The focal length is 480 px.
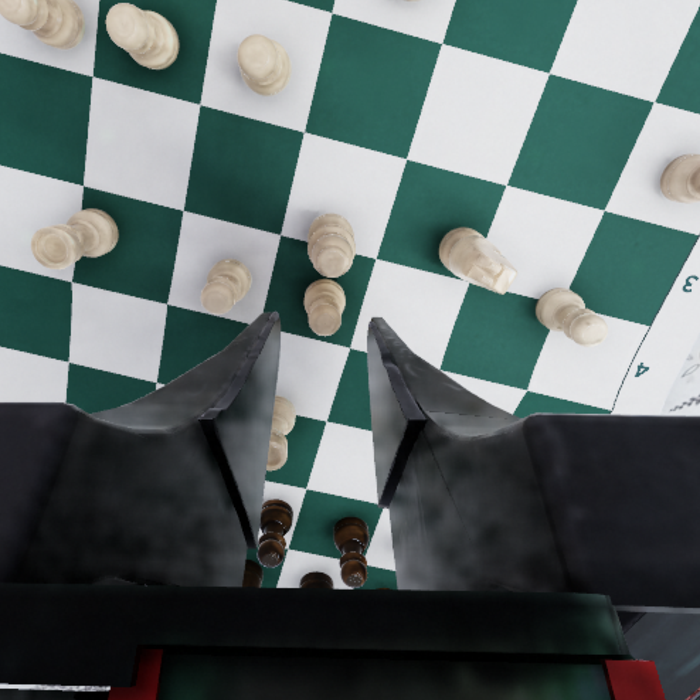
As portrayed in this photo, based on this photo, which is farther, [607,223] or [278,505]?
[278,505]

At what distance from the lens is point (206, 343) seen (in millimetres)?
189

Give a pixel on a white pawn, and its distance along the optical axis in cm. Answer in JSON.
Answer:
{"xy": [268, 72], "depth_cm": 12.9}

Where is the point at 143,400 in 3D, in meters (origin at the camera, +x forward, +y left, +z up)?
(0.080, 0.036, -0.008)

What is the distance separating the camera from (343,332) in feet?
0.62

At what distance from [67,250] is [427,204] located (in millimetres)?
123

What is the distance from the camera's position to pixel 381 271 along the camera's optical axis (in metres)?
0.18

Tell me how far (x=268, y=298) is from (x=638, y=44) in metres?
0.15

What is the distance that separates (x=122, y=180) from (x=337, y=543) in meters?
0.18

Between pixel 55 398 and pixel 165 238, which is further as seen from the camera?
pixel 55 398

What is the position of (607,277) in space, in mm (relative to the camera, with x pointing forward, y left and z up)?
(188, -97, 29)

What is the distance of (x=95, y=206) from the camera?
165mm

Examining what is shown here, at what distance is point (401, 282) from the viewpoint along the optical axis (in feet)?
0.60

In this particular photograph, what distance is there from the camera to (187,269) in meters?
0.18

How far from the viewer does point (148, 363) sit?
193 millimetres

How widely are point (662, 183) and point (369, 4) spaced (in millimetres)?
118

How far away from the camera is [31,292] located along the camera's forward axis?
0.578 ft

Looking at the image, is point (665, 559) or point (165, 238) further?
point (165, 238)
